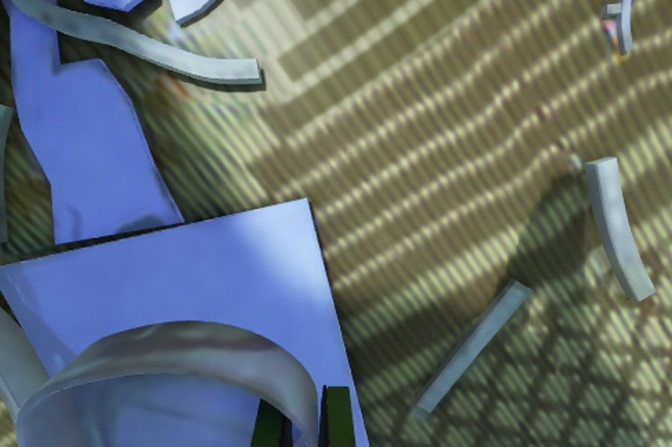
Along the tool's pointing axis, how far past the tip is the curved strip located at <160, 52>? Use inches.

Close to 2.1in.

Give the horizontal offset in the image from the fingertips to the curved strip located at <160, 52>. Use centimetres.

6.6cm left, more or less.

